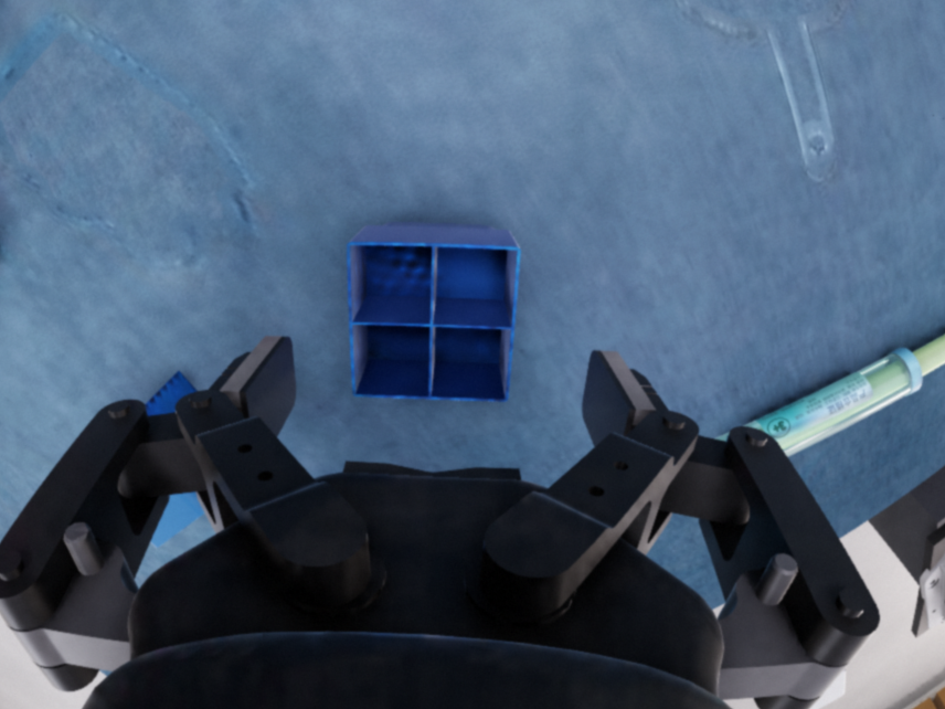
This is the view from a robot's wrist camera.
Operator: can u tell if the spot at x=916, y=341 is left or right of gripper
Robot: Right, no doubt.
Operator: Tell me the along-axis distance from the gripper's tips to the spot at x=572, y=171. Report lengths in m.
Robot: The spot at x=572, y=171: 0.107 metres.
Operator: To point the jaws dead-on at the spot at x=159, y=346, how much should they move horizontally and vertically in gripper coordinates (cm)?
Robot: Go 16.4 centimetres left and 3.5 centimetres down.
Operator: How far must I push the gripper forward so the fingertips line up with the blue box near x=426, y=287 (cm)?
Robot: About 8.3 centimetres, forward only.
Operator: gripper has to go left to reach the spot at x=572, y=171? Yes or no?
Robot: No
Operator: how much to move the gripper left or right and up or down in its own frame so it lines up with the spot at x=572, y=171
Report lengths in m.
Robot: To line the gripper up with the spot at x=572, y=171 in its own frame, it should move 0.059 metres right and 0.050 metres up.
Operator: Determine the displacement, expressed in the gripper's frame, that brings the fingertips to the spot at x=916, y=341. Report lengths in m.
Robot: Go 0.316 metres right, 0.029 metres down and 0.107 metres forward.
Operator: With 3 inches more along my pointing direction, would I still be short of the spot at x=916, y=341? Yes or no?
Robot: Yes
